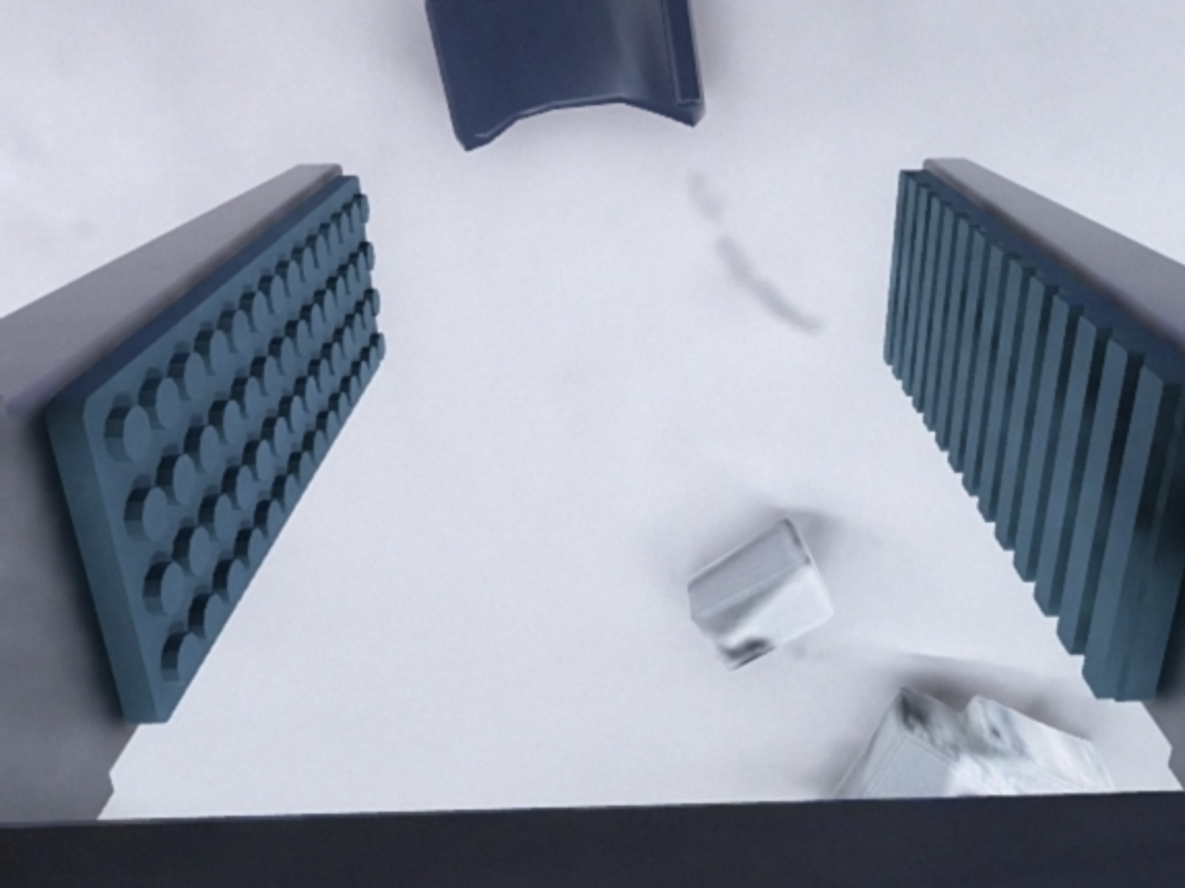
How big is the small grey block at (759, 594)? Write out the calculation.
Actual size ≈ 2.2 cm
Edge pixels: (698, 628), (815, 564)
Size in pixels = sqrt((815 - 698)^2 + (628 - 564)^2) = 133 px
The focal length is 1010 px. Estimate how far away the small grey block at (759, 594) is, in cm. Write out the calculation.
Distance = focal length * actual size / size in pixels = 1010 * 2.2 / 133 = 16.7 cm
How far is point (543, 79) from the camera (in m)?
0.133
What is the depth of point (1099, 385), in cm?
6.4
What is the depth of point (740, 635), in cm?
16.5
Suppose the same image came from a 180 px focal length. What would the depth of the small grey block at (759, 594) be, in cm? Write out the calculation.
Distance = focal length * actual size / size in pixels = 180 * 2.2 / 133 = 3.0 cm
